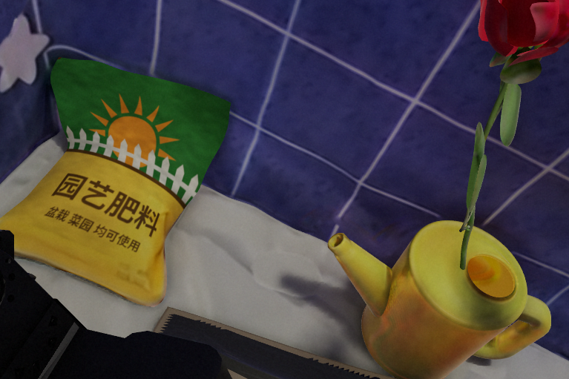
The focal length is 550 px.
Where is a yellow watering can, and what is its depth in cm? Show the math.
Pixel: (403, 310)
Edges: (362, 318), (516, 259)
Size in the image = √((516 − 362)² + (318 − 259)²) = 165 px
Real size ≈ 14.0 cm
Distance from the camera = focal length × real size ÷ size in the image = 550 × 14.0 ÷ 165 = 46.7 cm
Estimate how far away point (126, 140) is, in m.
0.526
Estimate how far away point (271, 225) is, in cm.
55.7
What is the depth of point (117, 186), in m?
0.491
